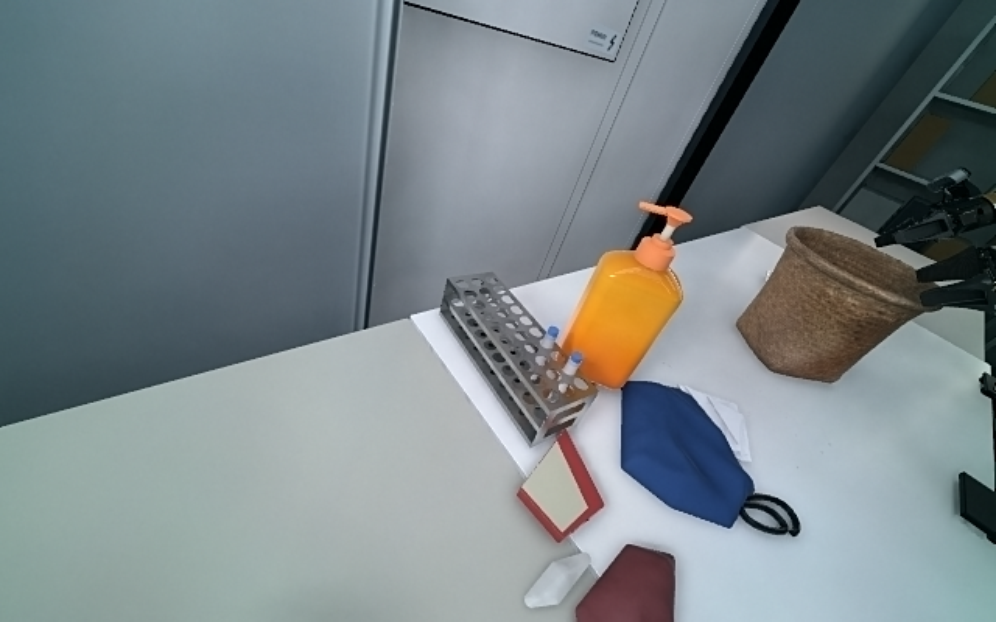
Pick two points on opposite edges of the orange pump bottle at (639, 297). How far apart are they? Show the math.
Actual size ≈ 11.9 cm
Edges: (596, 268), (670, 318)
Size in pixels = sqrt((670 - 596)^2 + (318 - 268)^2) = 89 px
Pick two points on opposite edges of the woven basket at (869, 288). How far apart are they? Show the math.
Actual size ≈ 30.3 cm
Edges: (803, 378), (876, 248)
Size in pixels = sqrt((876 - 803)^2 + (378 - 248)^2) = 149 px
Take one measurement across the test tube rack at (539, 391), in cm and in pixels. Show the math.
Actual size ≈ 27.8 cm
Edges: (465, 275), (570, 428)
Size in pixels = sqrt((570 - 465)^2 + (428 - 275)^2) = 186 px
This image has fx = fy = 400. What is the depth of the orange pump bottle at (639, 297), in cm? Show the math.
Depth = focal length * actual size / size in pixels = 400 * 11.9 / 89 = 53.5 cm
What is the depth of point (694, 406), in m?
0.63
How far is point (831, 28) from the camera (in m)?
1.69
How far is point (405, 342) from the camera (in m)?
0.61
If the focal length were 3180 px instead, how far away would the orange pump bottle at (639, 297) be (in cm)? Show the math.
Depth = focal length * actual size / size in pixels = 3180 * 11.9 / 89 = 425.2 cm
